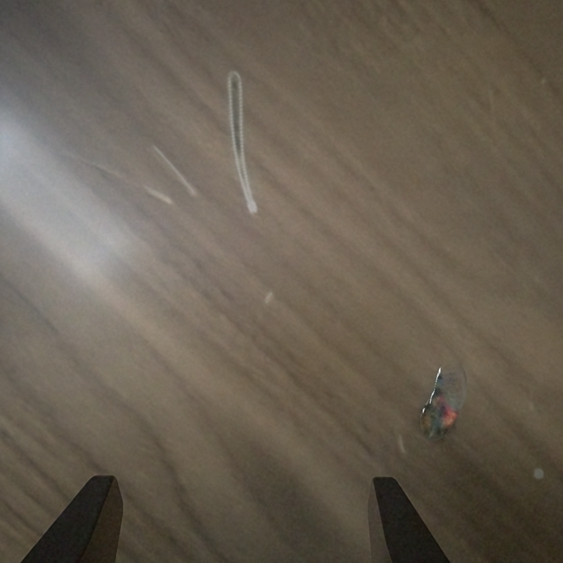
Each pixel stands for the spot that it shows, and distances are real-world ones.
Straight-line distance, the spot at (170, 164) to the spot at (332, 550): 13 cm.
distance from the spot at (486, 346) to the spot at (89, 396) is roughly 12 cm
Along the camera's viewing axis, the spot at (388, 441) is 18 cm out.
The depth at the spot at (486, 346) is 18 cm.
